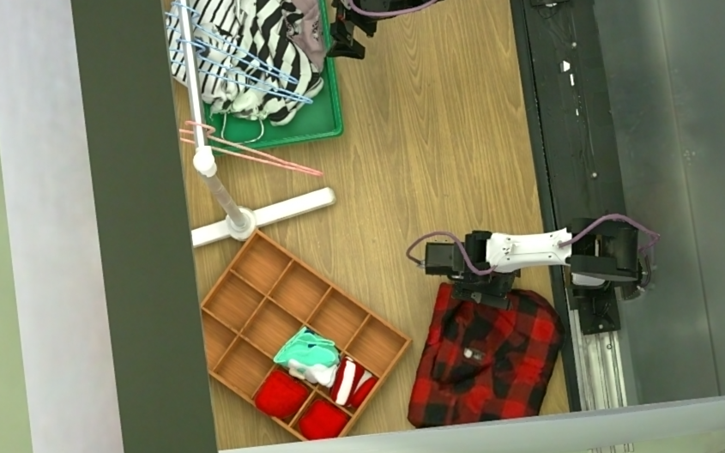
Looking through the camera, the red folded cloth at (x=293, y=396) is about 13.9 feet away.
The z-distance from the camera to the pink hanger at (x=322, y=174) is 13.2 feet.
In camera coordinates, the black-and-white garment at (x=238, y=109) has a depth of 14.3 feet.
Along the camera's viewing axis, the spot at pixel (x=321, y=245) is 14.2 feet out.
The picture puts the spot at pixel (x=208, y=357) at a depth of 14.2 feet.
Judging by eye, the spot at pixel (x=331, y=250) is 14.2 feet from the camera.
